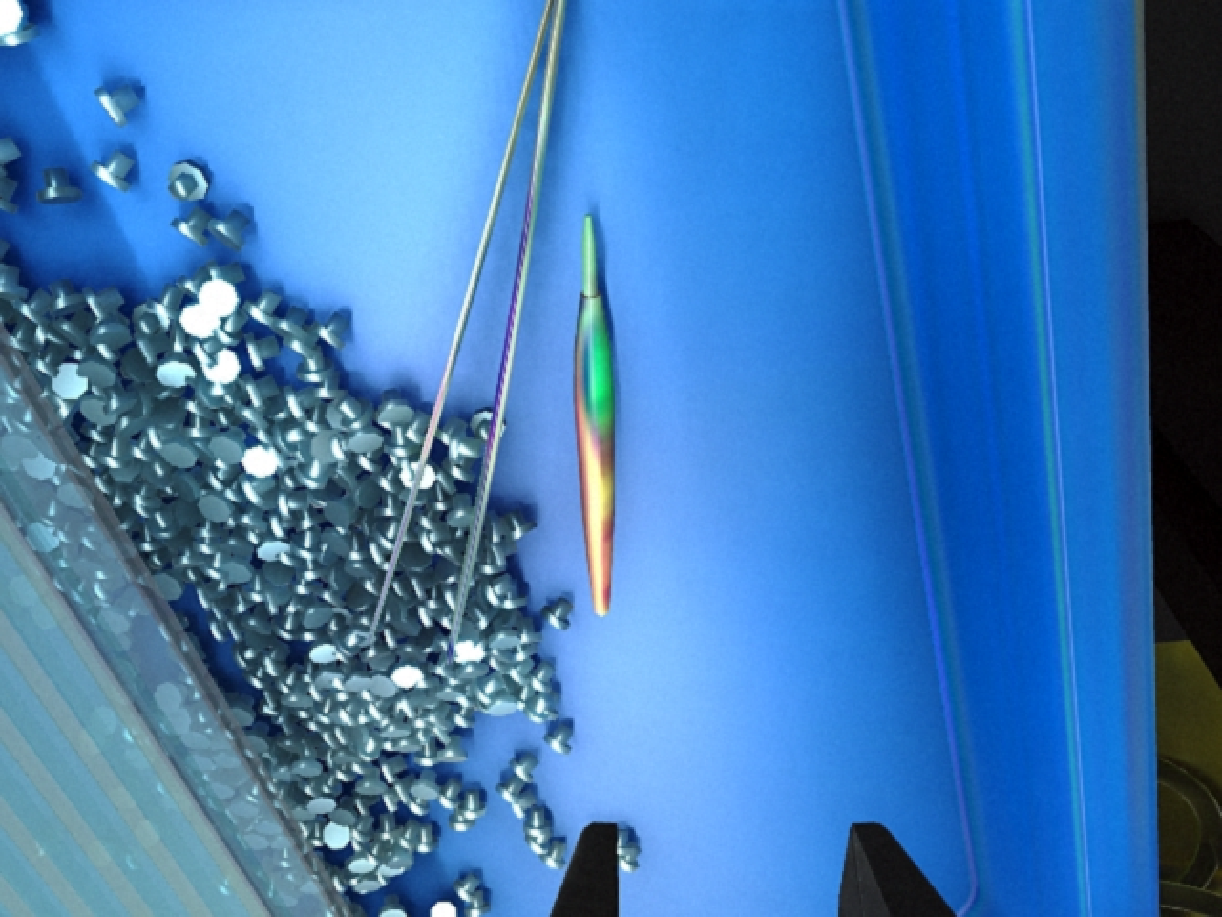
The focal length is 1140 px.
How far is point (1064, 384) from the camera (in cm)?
15.6
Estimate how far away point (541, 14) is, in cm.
15.9
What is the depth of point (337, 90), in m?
0.164
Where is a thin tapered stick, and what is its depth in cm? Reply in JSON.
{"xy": [587, 386], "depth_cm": 18.4}
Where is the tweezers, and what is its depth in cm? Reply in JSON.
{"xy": [539, 155], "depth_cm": 16.0}
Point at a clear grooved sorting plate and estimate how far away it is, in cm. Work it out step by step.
Position in the image: (146, 635)
Edges: (112, 656), (177, 618)
Size in pixels = sqrt((177 - 112)**2 + (656 - 618)**2) = 75 px
True size ~ 1.1 cm
Depth = focal length * true size / size in pixels = 1140 * 1.1 / 75 = 16.7 cm
